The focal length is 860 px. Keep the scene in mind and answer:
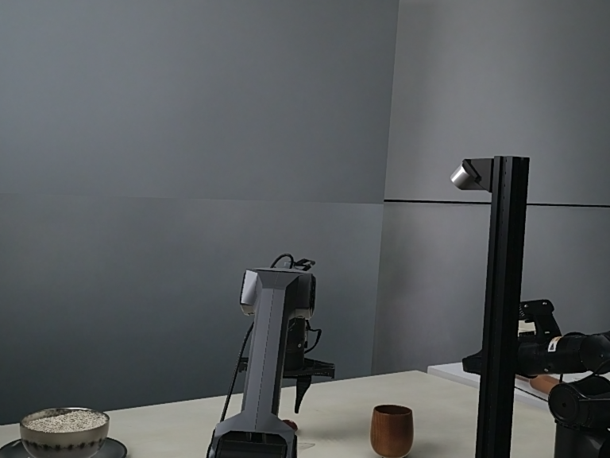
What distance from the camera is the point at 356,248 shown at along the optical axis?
89.73 inches

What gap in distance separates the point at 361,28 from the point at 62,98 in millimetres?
807

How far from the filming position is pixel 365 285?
90.92 inches

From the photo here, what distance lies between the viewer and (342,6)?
2177mm

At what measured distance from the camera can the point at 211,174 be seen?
202.9cm

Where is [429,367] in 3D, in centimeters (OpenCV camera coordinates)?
(30.4, 33.9, 209.9)

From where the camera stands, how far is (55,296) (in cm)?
185.8

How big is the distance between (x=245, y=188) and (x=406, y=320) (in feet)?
2.509

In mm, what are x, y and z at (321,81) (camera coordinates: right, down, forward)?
(41, -372, 2166)

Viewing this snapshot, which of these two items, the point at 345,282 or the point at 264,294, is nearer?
the point at 264,294

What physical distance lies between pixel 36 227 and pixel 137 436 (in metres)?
0.564

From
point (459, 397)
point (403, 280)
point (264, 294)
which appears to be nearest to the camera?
point (264, 294)

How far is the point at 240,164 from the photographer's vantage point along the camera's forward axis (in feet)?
6.781

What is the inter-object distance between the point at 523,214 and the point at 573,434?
1.395 ft

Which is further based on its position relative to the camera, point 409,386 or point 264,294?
point 409,386

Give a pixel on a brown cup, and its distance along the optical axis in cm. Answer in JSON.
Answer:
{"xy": [396, 422], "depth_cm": 142.5}

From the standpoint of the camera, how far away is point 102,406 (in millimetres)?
1941

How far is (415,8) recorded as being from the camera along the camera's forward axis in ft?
8.193
